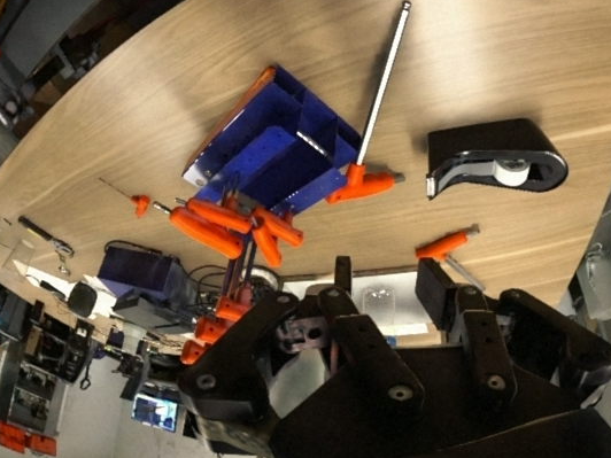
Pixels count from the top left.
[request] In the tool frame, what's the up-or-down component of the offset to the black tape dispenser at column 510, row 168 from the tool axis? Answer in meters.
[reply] 0.033 meters up
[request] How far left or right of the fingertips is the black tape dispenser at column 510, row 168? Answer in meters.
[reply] 0.160 meters right
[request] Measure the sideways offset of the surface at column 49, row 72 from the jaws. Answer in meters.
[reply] 0.301 meters left
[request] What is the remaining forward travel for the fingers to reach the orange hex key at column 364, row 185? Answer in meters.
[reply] around 0.206 meters
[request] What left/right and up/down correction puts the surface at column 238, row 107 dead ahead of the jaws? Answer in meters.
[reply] 0.121 meters left, then 0.091 meters up
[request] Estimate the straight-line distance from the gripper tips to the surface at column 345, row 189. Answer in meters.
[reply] around 0.192 meters
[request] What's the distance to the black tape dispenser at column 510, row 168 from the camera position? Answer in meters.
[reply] around 0.315 meters
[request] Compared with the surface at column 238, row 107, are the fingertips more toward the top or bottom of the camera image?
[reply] bottom
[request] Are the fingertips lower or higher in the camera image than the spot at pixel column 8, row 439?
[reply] higher
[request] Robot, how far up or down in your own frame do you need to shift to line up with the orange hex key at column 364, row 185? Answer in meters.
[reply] 0.004 meters up
